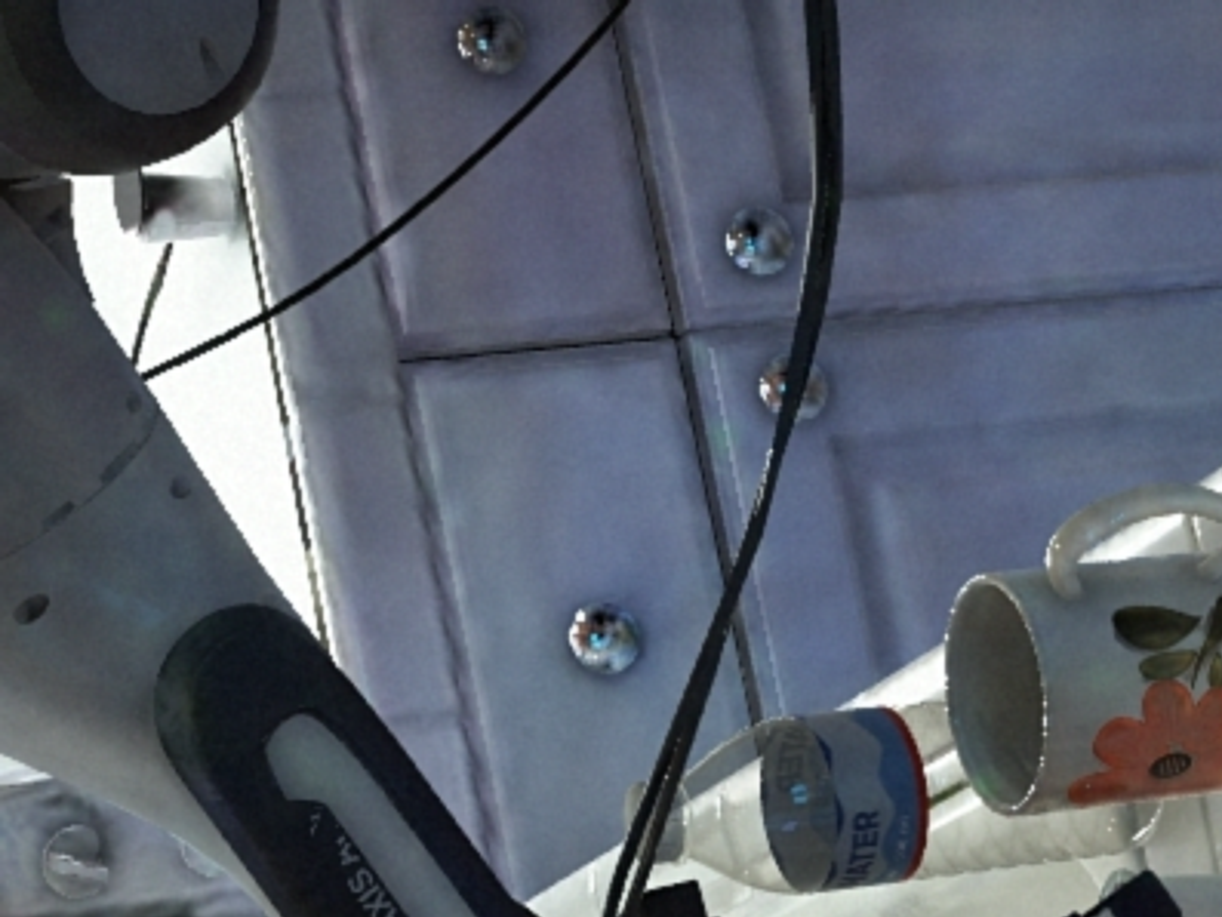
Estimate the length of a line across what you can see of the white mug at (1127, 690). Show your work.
Physical size ≈ 10.8 cm
Edges: (1105, 496), (1141, 802)
Size in the image = √((1141 − 1105)² + (802 − 496)²) = 308 px
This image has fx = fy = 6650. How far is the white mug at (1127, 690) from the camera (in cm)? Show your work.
Depth = focal length × physical size ÷ size in the image = 6650 × 10.8 ÷ 308 = 233.2 cm
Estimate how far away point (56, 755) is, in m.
2.019
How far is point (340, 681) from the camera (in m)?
2.012
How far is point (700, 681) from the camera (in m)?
2.159
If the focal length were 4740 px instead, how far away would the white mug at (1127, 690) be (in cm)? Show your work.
Depth = focal length × physical size ÷ size in the image = 4740 × 10.8 ÷ 308 = 166.2 cm
